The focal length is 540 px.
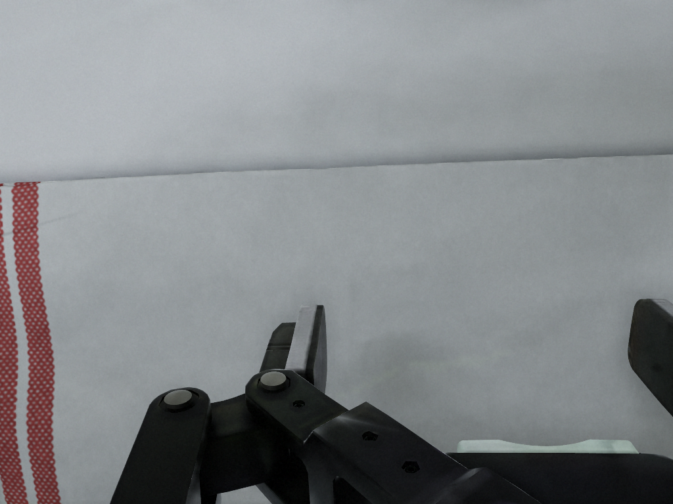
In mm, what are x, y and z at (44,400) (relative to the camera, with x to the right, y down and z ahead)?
(-106, 54, 197)

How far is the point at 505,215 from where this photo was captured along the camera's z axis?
18.5 centimetres

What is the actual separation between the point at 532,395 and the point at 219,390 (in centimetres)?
11.2

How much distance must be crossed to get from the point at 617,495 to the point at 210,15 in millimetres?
181

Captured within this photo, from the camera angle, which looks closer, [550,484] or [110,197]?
[550,484]

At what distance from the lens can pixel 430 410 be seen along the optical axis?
19.6 centimetres

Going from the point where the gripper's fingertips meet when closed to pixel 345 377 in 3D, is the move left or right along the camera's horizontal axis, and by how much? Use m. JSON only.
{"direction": "left", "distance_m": 0.037}

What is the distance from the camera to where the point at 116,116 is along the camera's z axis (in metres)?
0.194

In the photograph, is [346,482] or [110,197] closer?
[346,482]

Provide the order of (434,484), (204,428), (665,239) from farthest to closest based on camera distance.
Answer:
1. (665,239)
2. (204,428)
3. (434,484)

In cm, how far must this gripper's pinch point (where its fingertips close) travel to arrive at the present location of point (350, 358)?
4.8

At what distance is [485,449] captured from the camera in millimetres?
95

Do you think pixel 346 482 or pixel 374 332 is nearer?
pixel 346 482

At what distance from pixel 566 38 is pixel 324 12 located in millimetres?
82

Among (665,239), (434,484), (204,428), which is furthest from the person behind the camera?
(665,239)

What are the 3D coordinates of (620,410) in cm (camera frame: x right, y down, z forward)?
(10.0, 5.6, 19.2)

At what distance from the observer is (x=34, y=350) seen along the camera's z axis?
0.199 meters

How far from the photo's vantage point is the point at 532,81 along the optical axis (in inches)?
7.27

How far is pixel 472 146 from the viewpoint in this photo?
0.188m

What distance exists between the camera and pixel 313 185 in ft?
0.616

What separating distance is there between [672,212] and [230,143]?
15.3 cm

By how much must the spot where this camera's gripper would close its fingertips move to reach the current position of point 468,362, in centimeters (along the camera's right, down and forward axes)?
(0.7, 2.1, 2.5)

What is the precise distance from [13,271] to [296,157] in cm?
10.9

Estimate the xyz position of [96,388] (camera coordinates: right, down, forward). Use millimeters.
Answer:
(-87, 50, 198)

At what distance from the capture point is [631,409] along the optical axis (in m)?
0.191

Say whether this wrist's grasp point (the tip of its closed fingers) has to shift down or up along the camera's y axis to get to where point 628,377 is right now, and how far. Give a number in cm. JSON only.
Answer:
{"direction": "down", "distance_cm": 2.6}

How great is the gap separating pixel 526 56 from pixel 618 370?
4.47 inches
